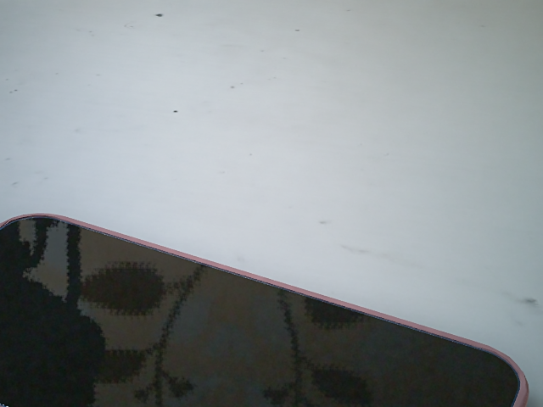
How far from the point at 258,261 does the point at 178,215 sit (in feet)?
0.109

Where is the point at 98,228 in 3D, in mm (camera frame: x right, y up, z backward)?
(-48, -7, -296)

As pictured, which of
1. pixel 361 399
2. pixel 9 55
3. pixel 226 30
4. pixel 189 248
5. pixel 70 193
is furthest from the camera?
pixel 226 30

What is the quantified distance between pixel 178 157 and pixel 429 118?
0.318ft

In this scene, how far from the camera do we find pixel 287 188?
341 millimetres

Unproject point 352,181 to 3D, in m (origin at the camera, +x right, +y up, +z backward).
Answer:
(0.026, 0.007, -0.348)

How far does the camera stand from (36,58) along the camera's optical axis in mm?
415

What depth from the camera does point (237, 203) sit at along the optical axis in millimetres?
332

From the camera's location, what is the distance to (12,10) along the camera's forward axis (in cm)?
45.5

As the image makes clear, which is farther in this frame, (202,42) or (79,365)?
(202,42)

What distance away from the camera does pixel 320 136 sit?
0.372m

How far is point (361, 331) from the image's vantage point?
0.262 m

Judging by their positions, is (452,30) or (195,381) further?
(452,30)

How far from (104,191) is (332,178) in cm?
7.4

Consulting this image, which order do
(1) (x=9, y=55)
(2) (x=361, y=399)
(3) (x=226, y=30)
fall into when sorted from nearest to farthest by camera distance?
(2) (x=361, y=399), (1) (x=9, y=55), (3) (x=226, y=30)

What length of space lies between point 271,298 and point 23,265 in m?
0.066

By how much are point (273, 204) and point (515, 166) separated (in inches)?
3.48

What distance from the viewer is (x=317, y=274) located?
0.302 meters

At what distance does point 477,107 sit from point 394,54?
0.052 m

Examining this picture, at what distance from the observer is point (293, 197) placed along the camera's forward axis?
0.337 m

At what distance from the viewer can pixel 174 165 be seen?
13.77 inches

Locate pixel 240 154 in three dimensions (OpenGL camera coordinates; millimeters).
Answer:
(-10, 16, -358)
